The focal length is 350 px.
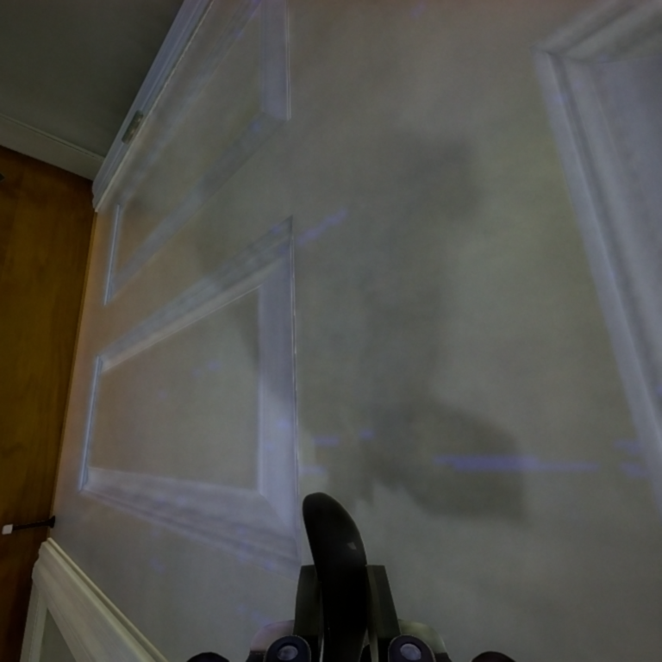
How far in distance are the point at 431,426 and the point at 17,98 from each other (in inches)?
41.30

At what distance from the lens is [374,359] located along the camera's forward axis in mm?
195

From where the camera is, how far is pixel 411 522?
0.540 feet

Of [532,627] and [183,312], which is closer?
[532,627]

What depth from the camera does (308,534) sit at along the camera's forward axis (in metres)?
0.129

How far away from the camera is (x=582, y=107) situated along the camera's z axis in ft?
0.482

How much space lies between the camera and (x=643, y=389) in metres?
0.117

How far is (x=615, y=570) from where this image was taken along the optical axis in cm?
11.3

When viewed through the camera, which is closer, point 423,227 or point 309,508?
point 309,508

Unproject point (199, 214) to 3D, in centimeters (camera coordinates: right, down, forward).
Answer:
(-15.8, -14.0, 41.6)

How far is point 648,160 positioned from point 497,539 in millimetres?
157

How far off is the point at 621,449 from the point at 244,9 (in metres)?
0.579

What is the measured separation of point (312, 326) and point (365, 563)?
0.142m

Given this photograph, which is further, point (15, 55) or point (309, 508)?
point (15, 55)

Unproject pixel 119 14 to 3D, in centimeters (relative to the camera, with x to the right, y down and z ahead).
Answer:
(-36.3, -54.3, 59.3)

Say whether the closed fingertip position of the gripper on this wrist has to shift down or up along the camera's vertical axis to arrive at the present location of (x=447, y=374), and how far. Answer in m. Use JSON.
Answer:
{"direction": "up", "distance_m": 0.079}

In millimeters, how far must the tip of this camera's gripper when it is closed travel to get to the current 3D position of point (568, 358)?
123

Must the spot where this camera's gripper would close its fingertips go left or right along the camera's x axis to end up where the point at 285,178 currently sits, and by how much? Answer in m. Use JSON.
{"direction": "left", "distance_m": 0.043}

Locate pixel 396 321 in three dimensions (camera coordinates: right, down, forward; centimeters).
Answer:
(3.6, -0.5, 18.9)

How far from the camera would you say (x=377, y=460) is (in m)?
0.183

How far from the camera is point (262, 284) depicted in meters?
0.295

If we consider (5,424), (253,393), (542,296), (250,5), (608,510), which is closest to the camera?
(608,510)

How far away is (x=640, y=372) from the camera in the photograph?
11.9 cm

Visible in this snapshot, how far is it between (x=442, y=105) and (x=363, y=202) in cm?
6.6

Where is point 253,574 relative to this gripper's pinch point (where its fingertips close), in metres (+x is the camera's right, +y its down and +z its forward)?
(-0.058, 0.069, 0.110)

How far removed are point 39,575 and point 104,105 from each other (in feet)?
3.178

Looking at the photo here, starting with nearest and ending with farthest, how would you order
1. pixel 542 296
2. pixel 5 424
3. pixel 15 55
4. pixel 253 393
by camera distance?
1. pixel 542 296
2. pixel 253 393
3. pixel 15 55
4. pixel 5 424
